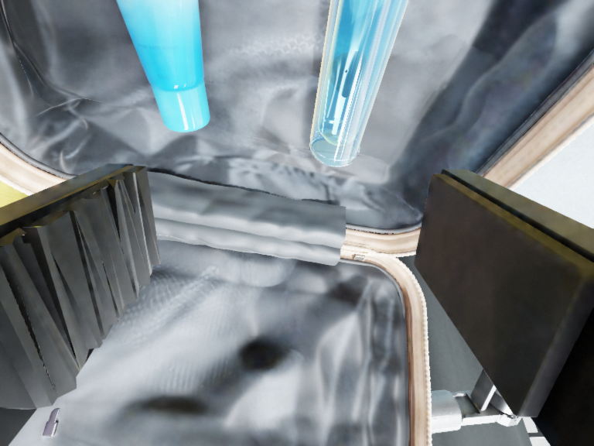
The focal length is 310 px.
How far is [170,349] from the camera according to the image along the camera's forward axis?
8.45 inches

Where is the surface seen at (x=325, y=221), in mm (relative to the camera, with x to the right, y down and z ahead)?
(21, -1, 227)

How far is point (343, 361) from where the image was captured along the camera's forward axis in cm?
22.6

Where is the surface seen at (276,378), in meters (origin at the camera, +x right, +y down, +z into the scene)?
(-0.014, 0.106, 0.212)

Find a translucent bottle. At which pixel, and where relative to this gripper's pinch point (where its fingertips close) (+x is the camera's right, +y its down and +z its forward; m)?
(368, 49), offset (0.037, -0.083, 0.067)

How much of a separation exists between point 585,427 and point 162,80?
0.202 m

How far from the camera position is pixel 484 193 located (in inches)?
2.44

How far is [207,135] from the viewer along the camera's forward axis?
232 mm

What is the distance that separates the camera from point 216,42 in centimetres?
18.1

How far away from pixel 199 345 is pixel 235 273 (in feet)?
0.182

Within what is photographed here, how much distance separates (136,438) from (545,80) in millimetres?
304

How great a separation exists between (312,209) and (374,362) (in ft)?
0.400

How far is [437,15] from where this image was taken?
166 mm

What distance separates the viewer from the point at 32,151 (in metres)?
0.203

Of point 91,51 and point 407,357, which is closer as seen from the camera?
point 91,51

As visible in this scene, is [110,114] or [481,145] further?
[110,114]

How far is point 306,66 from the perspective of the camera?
0.625ft

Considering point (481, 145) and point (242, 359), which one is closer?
point (481, 145)
